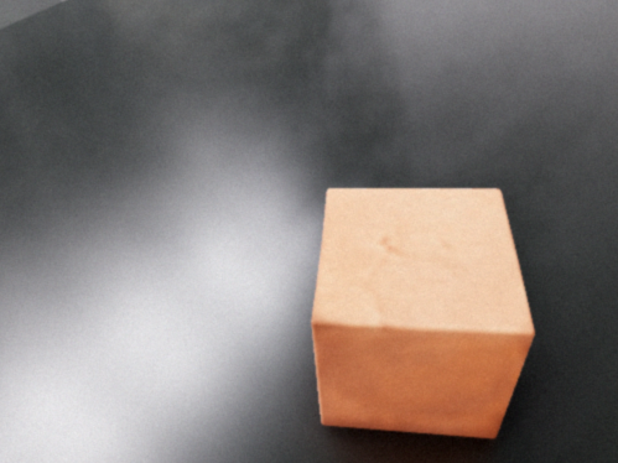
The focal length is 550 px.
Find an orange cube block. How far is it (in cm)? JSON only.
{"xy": [417, 359], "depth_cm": 9.1}
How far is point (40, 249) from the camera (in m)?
0.161
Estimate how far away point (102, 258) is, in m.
0.155
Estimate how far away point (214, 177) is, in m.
0.177
